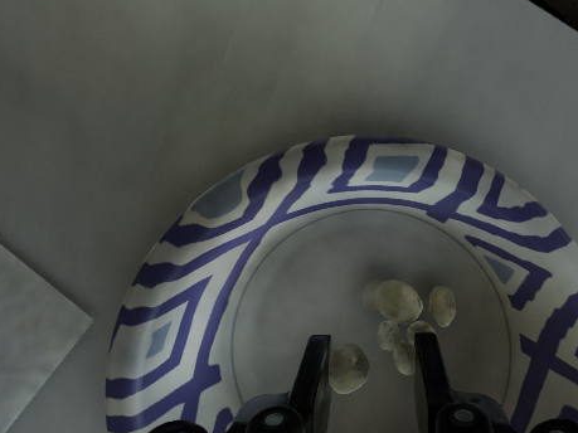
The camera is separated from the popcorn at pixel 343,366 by 0.142 m.
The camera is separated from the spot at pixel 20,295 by 0.192 m.
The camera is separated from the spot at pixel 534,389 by 0.148 m.
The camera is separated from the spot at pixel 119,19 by 0.167 m.
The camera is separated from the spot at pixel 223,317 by 0.173 m.
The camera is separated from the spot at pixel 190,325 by 0.161 m.
